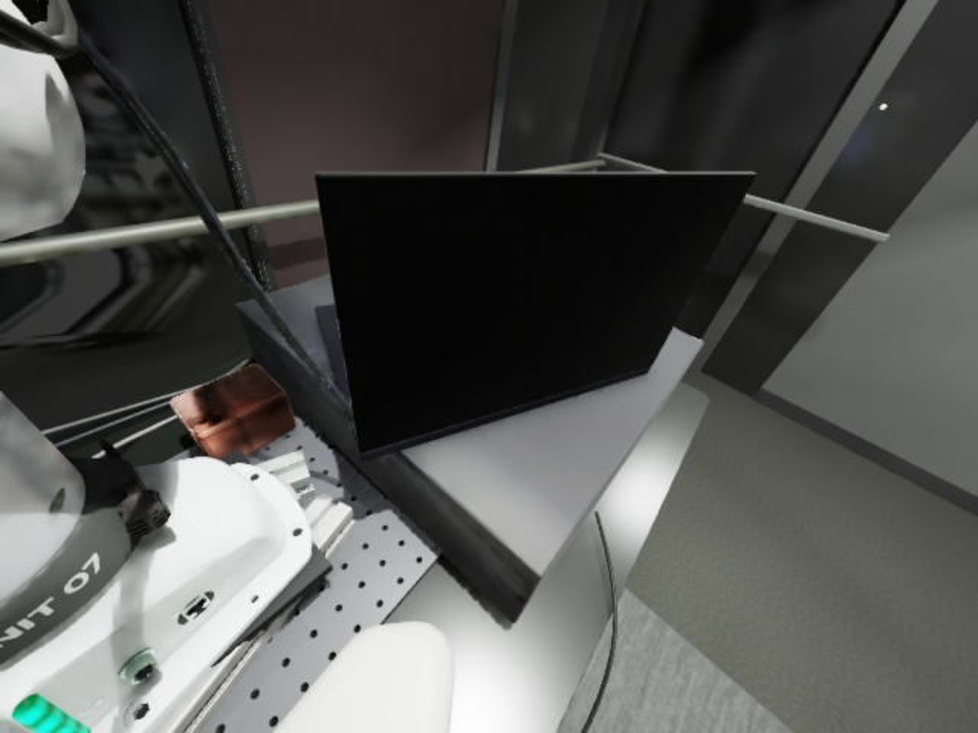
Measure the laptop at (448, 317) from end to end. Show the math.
Actual size ≈ 41.6 cm
Edge pixels: (316, 317), (678, 317)
Size in pixels = 678 − 316 = 362 px
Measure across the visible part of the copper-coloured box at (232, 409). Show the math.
Actual size ≈ 9.3 cm
Edge pixels: (219, 379), (251, 453)
Size in pixels = √((251 − 219)² + (453 − 379)²) = 81 px
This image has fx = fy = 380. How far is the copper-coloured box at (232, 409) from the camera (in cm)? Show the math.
Distance from the camera = focal length × actual size / size in pixels = 380 × 9.3 / 81 = 43.6 cm
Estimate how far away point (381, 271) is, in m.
0.225
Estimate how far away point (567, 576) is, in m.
0.402
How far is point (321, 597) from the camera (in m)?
0.350
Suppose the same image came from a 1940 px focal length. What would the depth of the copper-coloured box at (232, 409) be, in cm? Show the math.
Distance from the camera = focal length × actual size / size in pixels = 1940 × 9.3 / 81 = 222.7 cm
